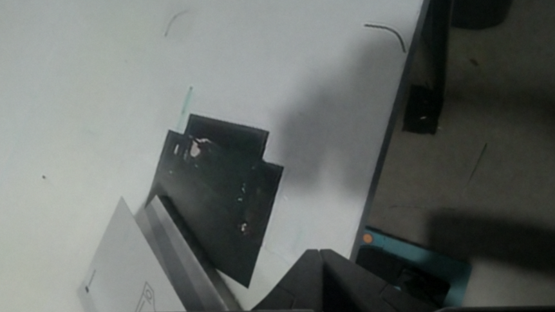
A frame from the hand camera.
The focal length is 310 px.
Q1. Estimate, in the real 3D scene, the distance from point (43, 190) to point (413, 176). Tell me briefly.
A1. The distance separating point (43, 190) and point (413, 176) is roughly 868 mm.

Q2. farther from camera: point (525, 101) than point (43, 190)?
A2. yes

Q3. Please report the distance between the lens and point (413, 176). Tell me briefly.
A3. Relative to the camera, point (413, 176) sits at a depth of 915 mm.

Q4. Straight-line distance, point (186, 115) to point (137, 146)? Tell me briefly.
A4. In the real scene, point (186, 115) and point (137, 146) are separated by 77 mm, point to point.

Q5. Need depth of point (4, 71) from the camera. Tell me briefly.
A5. Point (4, 71) has a depth from the camera of 556 mm.

